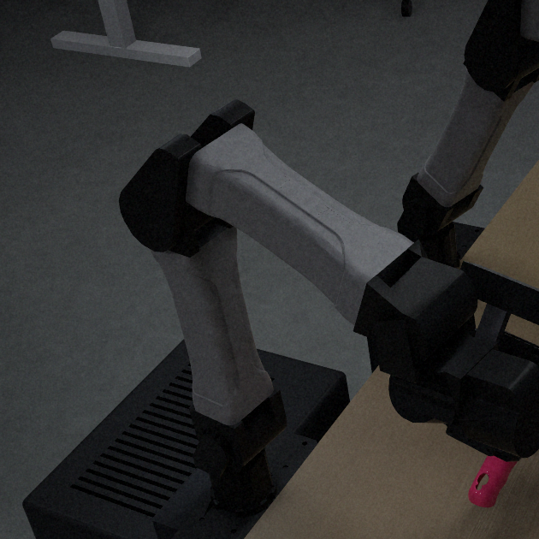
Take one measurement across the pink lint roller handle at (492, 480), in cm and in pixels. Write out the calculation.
True size: about 2.6 cm
Opposite edges: (477, 473), (502, 486)
Size in the image = sqrt((502 - 477)^2 + (486 - 473)^2) = 28 px
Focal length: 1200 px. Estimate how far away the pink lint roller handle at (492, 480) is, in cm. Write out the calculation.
Distance from the camera = focal length * true size / size in the image = 1200 * 2.6 / 28 = 111.4 cm
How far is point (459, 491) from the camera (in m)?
1.220
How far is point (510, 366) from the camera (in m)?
0.886
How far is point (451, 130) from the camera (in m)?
1.356
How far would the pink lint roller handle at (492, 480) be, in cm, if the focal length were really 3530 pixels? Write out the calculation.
Distance from the camera = focal length * true size / size in the image = 3530 * 2.6 / 28 = 327.8 cm
